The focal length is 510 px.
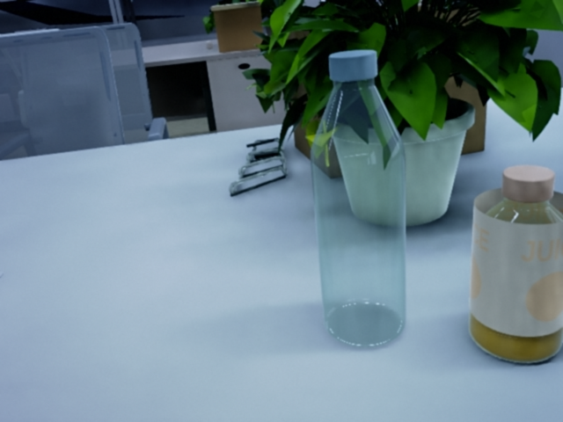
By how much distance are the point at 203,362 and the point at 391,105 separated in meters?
0.279

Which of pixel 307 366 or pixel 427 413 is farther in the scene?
pixel 307 366

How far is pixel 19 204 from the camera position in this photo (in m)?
0.808

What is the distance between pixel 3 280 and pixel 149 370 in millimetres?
272

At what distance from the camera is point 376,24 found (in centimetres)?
47.7

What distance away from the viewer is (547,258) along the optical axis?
332 millimetres

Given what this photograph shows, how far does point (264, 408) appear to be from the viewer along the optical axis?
1.167 ft

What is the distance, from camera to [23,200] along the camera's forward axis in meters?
0.826

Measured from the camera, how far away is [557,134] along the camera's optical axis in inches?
33.81

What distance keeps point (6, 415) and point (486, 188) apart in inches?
23.09

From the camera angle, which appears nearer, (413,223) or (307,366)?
(307,366)

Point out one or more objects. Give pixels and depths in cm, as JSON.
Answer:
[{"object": "water bottle", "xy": [369, 264], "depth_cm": 37.0}, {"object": "wire rack", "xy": [268, 156], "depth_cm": 89.7}]

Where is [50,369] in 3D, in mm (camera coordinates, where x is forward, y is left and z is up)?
(419, 188, -129)

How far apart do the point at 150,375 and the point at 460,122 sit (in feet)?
1.276

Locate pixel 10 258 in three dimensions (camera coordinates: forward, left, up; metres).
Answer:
(0.624, 0.329, -0.058)

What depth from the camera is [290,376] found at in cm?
38.2

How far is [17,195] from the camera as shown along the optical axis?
33.47 inches

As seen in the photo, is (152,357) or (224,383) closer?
(224,383)
